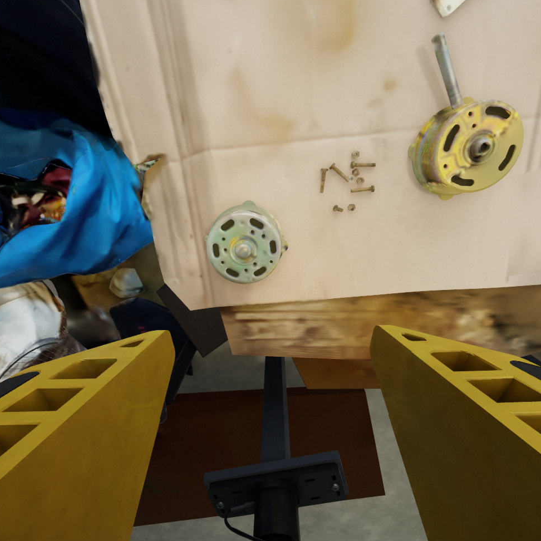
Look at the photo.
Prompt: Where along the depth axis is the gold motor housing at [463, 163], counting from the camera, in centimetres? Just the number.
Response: 22.8

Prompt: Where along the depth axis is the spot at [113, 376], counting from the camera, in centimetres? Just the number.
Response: 6.1

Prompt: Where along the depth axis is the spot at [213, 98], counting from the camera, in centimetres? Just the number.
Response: 24.0

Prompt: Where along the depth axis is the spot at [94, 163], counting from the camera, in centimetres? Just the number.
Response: 56.1

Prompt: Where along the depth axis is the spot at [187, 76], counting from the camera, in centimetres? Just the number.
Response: 23.4

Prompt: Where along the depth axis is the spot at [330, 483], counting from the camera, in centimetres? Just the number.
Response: 37.6

